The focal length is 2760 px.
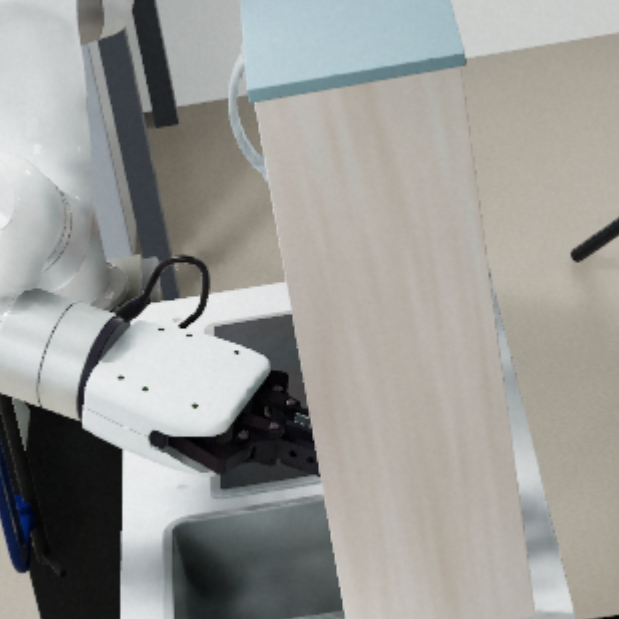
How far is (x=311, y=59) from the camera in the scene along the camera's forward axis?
1620 millimetres

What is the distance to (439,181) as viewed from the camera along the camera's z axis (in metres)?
1.630

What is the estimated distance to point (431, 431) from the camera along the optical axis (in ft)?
5.595

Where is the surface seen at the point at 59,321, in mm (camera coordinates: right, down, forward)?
(-164, 8, 1808)

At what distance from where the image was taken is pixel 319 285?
1.656 meters

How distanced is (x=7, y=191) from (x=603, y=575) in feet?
5.235

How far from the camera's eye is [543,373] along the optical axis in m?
3.718

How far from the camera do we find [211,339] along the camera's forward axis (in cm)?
183.6

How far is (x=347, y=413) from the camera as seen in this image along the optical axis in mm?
1696

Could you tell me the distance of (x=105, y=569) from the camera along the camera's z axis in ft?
8.304

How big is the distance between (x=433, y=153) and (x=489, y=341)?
5.12 inches

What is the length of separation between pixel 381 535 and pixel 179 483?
0.292m

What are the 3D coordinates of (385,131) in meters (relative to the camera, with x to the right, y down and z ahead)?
(0.044, -0.104, 1.614)

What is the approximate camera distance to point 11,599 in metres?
3.419

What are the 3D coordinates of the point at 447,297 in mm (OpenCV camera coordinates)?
(83, -7, 1665)
